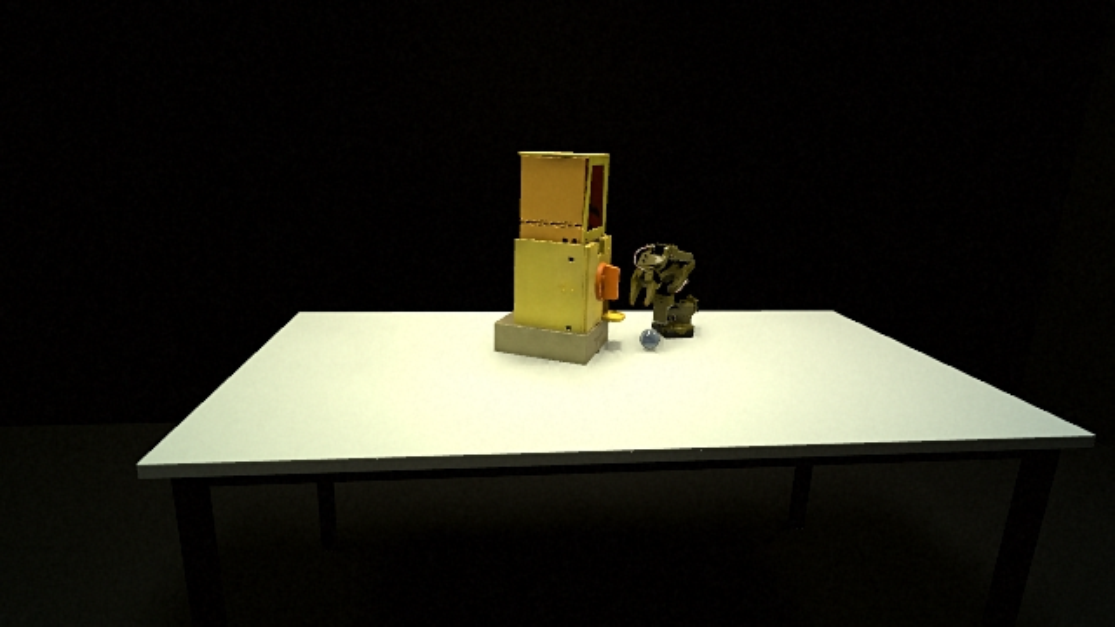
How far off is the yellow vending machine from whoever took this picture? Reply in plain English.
The yellow vending machine sits 141 cm from the camera.
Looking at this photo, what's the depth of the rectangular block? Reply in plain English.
The depth at the rectangular block is 147 cm.
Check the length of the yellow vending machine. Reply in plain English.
At full length, the yellow vending machine measures close to 39 cm.
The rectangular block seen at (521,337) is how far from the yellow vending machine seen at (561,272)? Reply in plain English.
Measured in 3D, the distance from the yellow vending machine seen at (561,272) to the rectangular block seen at (521,337) is 19 cm.
